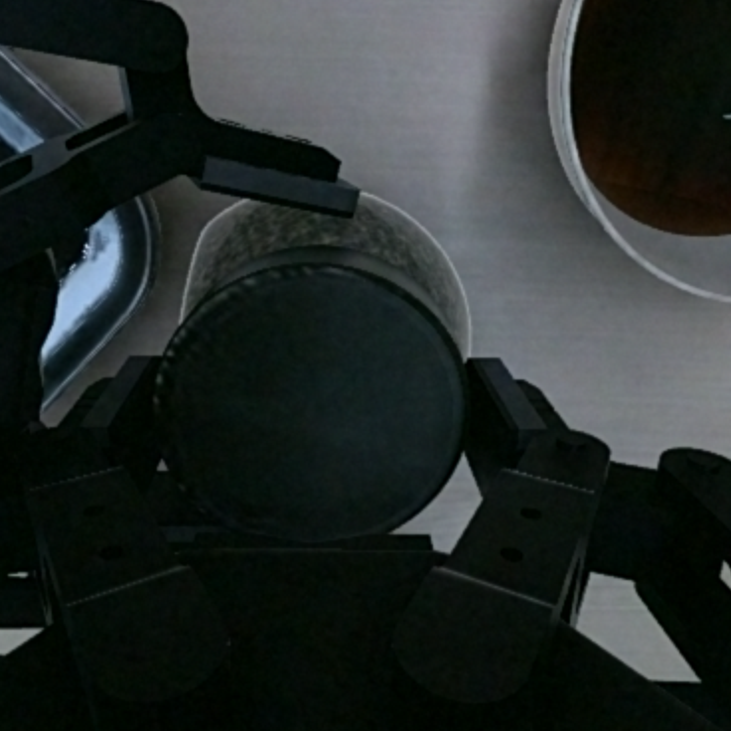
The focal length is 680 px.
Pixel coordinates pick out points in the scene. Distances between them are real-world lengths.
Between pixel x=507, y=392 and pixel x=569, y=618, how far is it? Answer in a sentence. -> My estimate is 4.9 centimeters.
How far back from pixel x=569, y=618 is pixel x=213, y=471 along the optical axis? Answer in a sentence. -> Pixel x=213, y=471 sits 5.2 centimeters further back.
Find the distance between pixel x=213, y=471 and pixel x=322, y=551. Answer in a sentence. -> I get 6.6 centimeters.
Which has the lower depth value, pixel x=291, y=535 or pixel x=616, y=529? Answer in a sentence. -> Pixel x=616, y=529 is nearer.
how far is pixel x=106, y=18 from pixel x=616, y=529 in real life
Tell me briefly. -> ~12.0 centimeters
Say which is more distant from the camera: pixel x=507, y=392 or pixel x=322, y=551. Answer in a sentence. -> The more distant is pixel x=507, y=392.
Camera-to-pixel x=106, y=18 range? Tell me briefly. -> Approximately 11.4 centimeters.
